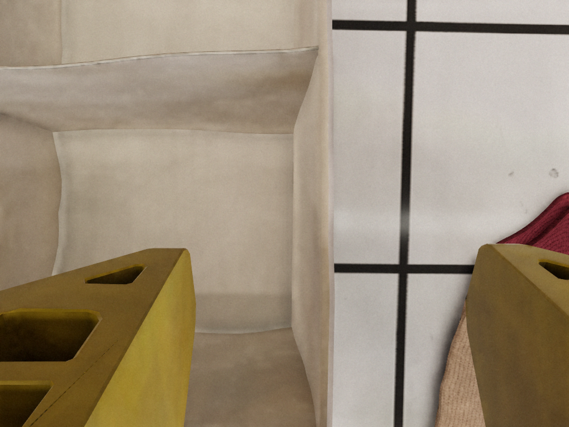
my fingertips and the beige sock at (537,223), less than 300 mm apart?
Yes
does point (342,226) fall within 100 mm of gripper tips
No
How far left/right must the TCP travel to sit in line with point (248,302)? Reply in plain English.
Maybe 18 mm to the left.
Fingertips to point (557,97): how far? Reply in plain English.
It measures 207 mm.
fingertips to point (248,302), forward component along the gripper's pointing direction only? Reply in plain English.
Approx. 76 mm.
